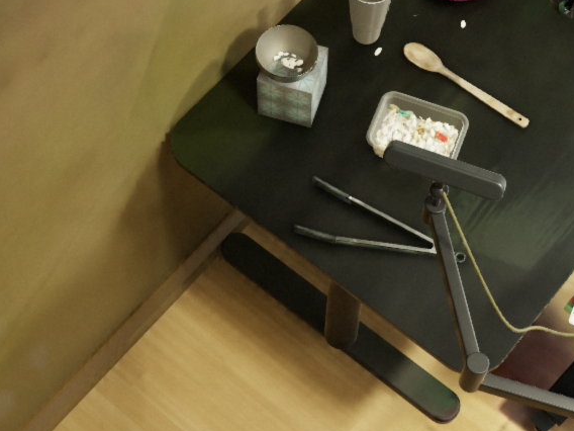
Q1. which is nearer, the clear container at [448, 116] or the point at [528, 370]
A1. The clear container at [448, 116]

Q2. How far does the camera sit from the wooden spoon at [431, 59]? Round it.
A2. 253cm

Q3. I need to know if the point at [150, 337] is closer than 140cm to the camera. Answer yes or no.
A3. No

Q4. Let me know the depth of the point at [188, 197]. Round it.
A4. 277cm

